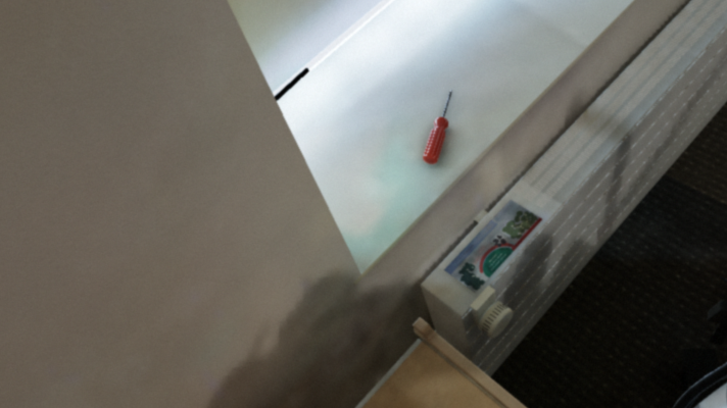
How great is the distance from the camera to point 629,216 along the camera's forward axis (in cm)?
176.1

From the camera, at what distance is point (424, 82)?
3.911 ft

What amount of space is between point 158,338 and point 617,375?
1246 mm

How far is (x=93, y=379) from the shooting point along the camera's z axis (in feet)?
2.181

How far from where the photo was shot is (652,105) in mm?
1226

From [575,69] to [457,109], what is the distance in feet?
0.823

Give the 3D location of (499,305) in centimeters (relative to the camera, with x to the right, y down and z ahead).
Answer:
(25.1, 18.7, 109.3)

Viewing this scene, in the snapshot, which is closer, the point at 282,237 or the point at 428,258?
the point at 282,237

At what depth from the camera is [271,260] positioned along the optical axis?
784 millimetres

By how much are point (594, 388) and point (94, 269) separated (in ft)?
4.377

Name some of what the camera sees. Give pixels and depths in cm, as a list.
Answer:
- red screwdriver [429, 155]: 105.2 cm

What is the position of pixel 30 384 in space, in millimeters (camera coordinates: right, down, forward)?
(-342, 185, 603)

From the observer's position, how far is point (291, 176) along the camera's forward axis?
72.5cm

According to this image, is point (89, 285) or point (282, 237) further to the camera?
point (282, 237)

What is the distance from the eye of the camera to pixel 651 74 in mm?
1269

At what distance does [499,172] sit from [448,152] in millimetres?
144

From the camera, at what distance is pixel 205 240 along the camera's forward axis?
676mm

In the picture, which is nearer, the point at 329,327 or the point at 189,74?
the point at 189,74
